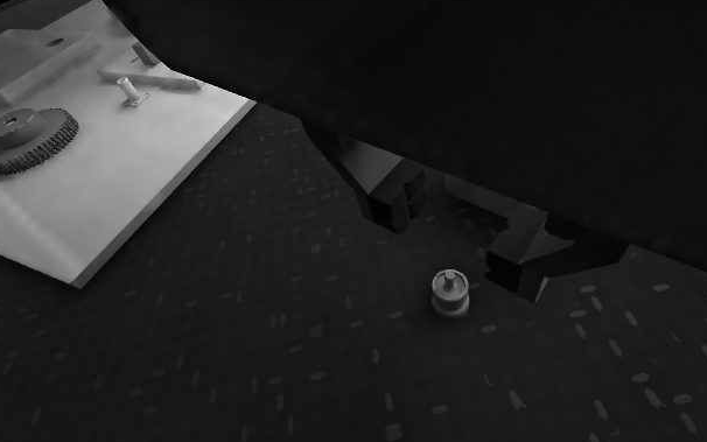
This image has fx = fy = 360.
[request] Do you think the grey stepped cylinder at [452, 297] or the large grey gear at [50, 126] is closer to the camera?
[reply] the grey stepped cylinder
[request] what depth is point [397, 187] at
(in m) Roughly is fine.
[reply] ~0.11 m
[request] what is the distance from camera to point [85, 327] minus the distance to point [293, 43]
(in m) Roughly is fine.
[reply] ~0.11 m
